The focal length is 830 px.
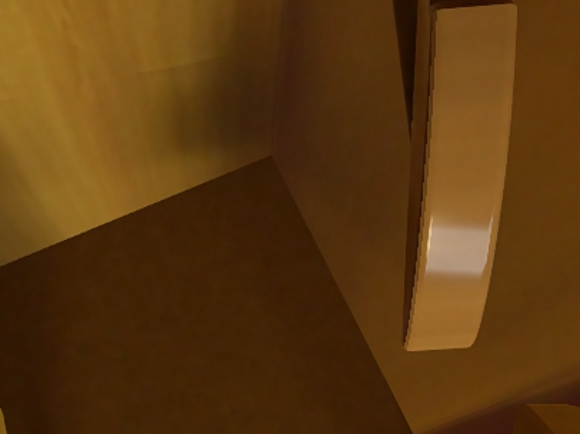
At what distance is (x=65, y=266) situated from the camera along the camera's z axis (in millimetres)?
1214

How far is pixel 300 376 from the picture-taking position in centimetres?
118.5

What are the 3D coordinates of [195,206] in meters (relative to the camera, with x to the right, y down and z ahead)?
(-0.143, -0.016, 1.255)

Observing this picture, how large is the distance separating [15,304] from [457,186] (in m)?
1.135

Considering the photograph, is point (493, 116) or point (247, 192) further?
point (247, 192)

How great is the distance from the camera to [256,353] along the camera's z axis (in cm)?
119.1

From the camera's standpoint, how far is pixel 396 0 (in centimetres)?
18.1

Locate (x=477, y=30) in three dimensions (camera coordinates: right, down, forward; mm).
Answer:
(31, -31, 139)

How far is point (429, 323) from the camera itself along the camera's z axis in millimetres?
164

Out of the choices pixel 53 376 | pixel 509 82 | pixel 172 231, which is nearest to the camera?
pixel 509 82

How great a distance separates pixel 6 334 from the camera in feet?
3.864

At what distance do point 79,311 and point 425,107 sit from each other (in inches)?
43.65

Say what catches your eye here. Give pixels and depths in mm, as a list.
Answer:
- brown wooden hanger (459, 16): 139 mm

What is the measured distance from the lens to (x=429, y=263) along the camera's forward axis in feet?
0.507

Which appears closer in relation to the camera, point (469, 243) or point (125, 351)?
point (469, 243)

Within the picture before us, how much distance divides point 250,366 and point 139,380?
156 mm

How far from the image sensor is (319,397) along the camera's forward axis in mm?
1177

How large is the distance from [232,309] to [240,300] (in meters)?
0.018
